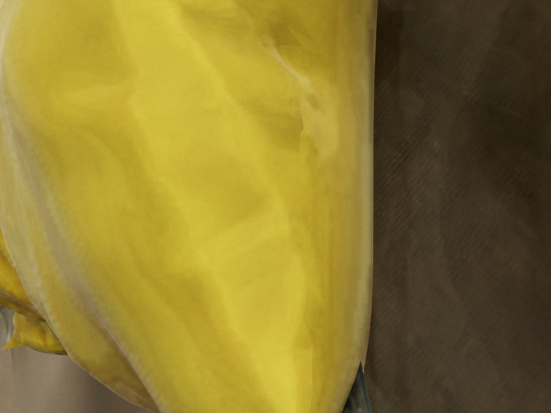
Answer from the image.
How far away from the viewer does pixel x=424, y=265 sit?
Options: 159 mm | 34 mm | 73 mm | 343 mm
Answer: 343 mm
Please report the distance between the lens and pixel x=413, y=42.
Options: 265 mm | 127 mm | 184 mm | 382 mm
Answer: 382 mm
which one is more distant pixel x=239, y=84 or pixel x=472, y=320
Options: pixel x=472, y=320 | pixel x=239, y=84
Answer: pixel x=472, y=320
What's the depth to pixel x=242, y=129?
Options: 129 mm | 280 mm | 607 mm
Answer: 129 mm
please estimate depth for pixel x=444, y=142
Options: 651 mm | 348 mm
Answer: 348 mm
